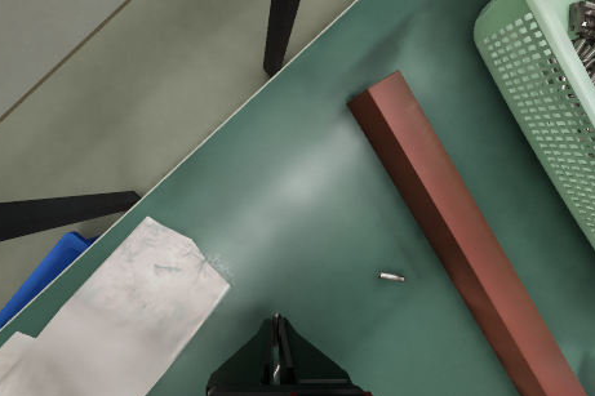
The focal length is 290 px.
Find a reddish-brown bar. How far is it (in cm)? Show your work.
Pixel: (505, 308)
Opposite edges: (445, 270), (498, 240)
Apparent size = sqrt((498 - 445)^2 + (270 - 240)^2) = 61 px
True size ≈ 4.6 cm
Distance from the camera = focal length * true size / apparent size = 290 * 4.6 / 61 = 21.9 cm
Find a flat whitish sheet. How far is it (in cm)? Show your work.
Pixel: (156, 288)
Opposite edges: (64, 304), (145, 395)
Apparent size = sqrt((145 - 64)^2 + (395 - 304)^2) = 122 px
True size ≈ 9.0 cm
Distance from the camera = focal length * true size / apparent size = 290 * 9.0 / 122 = 21.4 cm
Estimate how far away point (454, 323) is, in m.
0.233
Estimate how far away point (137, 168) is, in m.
0.928
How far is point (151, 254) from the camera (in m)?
0.214
